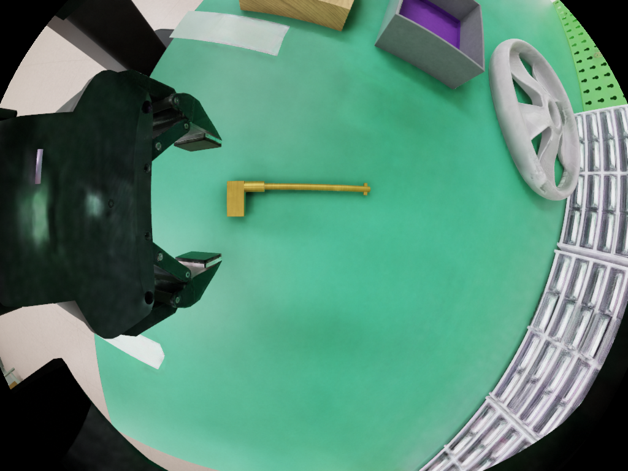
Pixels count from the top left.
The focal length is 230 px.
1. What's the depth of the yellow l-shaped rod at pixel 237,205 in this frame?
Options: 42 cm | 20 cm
20 cm
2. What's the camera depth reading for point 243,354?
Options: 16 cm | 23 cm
23 cm
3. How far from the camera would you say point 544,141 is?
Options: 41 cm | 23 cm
23 cm
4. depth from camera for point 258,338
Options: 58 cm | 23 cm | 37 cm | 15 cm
23 cm
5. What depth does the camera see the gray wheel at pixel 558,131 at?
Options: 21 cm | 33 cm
21 cm
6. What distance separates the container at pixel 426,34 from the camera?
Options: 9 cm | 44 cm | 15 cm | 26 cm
15 cm
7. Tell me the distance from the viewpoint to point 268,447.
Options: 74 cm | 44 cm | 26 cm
26 cm
